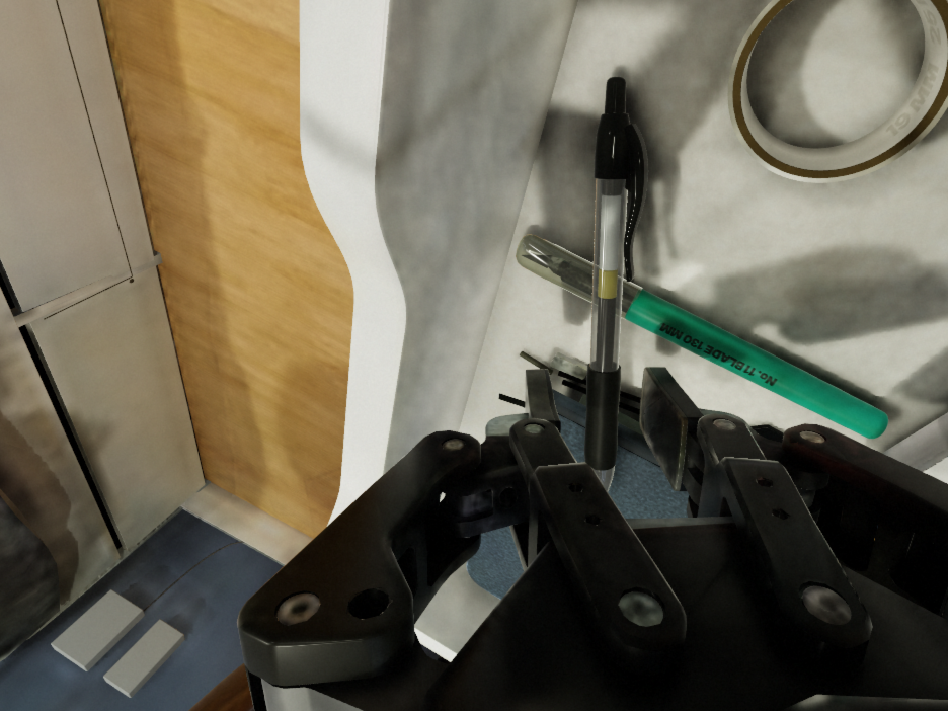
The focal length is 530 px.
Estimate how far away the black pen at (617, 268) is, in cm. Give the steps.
True size ≈ 13.1 cm
Opposite edges: (609, 485), (624, 79)
Size in the image = √((624 − 609)² + (485 − 79)²) = 406 px
Distance from the camera = focal length × true size ÷ size in the image = 530 × 13.1 ÷ 406 = 17.1 cm
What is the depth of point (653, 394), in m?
0.154
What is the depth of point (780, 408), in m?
0.188
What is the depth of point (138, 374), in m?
1.182
